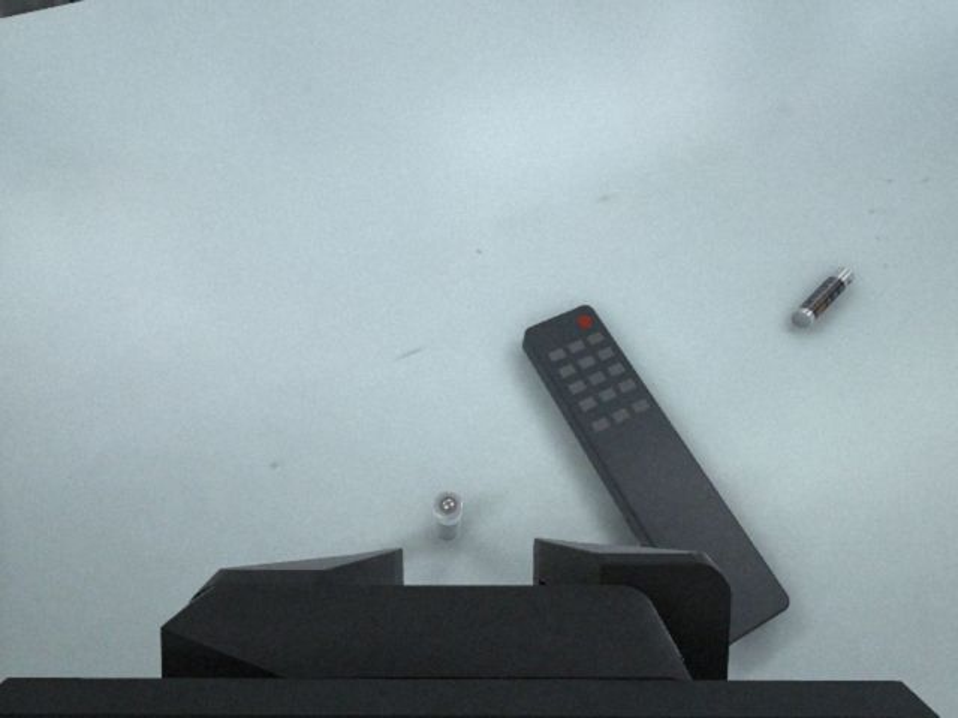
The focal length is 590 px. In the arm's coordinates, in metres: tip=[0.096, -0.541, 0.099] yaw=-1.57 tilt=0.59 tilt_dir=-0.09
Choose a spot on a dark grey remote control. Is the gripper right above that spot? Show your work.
Dark grey remote control: pixel (687, 519)
Going straight down, the gripper lands at: (460, 595)
Offset right in the image ≈ 0.091 m
Offset up in the image ≈ 0.027 m
Image right, in the arm's axes = (cos(yaw), sin(yaw)) = (cos(-1.57), sin(-1.57)) = (0.001, -1.000)
Image up, in the arm's axes = (-sin(yaw), cos(yaw)) = (1.000, 0.001)
Move = offset right * image right + offset up * image up = 0.091 * (0.001, -1.000) + 0.027 * (1.000, 0.001) = (0.027, -0.091) m
Goal = tip + move = (0.096, -0.541) + (0.027, -0.091) = (0.123, -0.632) m
Distance to move = sqrt(0.027^2 + (-0.091)^2) = 0.095 m
Lined up (within 0.02 m)? 0.095 >= 0.02, so no
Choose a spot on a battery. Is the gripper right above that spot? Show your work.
Battery: pixel (840, 275)
Going straight down, the gripper lands at: (460, 595)
Offset right in the image ≈ 0.195 m
Offset up in the image ≈ 0.154 m
Image right, in the arm's axes = (cos(yaw), sin(yaw)) = (cos(-1.57), sin(-1.57)) = (0.001, -1.000)
Image up, in the arm's axes = (-sin(yaw), cos(yaw)) = (1.000, 0.001)
Move = offset right * image right + offset up * image up = 0.195 * (0.001, -1.000) + 0.154 * (1.000, 0.001) = (0.154, -0.195) m
Goal = tip + move = (0.096, -0.541) + (0.154, -0.195) = (0.250, -0.736) m
Distance to move = sqrt(0.154^2 + (-0.195)^2) = 0.248 m
Lined up (within 0.02 m)? 0.248 >= 0.02, so no
